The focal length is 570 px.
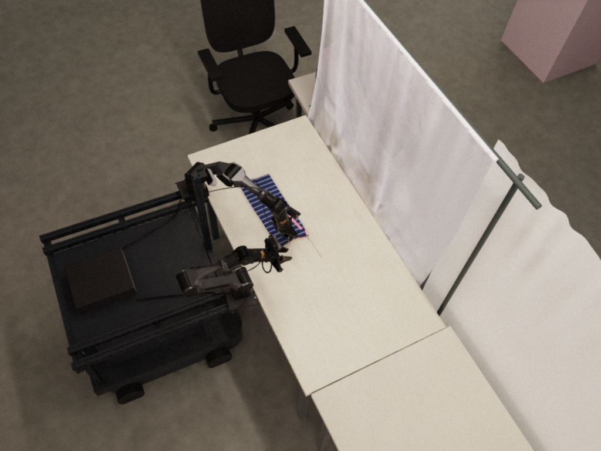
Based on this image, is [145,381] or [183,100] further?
[183,100]

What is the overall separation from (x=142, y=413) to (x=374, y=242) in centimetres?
150.9

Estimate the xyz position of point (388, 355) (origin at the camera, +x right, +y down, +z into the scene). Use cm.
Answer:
(38.2, 56.2, 247.4)

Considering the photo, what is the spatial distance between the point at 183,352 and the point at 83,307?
638 millimetres

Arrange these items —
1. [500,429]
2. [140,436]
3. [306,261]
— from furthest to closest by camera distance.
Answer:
[140,436] > [306,261] > [500,429]

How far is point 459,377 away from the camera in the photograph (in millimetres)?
2424

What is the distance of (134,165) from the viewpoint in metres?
3.871

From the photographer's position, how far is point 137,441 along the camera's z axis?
2921mm

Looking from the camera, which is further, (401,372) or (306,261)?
(306,261)

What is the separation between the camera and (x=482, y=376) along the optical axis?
2433 mm

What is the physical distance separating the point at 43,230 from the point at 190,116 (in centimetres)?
128.4

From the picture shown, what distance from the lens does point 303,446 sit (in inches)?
115.85

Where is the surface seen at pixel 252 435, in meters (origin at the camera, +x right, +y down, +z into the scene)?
(-0.248, 1.086, 2.961)

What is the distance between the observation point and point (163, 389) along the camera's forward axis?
120.86 inches

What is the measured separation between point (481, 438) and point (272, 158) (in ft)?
5.453

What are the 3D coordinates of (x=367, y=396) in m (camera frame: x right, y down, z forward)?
(0.278, 0.707, 2.364)

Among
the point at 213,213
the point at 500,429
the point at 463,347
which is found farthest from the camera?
the point at 213,213

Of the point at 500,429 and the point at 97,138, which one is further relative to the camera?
the point at 97,138

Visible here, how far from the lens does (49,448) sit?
2.884 meters

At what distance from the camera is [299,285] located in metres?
2.627

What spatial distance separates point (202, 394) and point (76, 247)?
1.024 metres

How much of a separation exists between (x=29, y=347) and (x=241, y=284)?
150.2 centimetres

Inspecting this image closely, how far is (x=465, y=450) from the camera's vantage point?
226.5cm
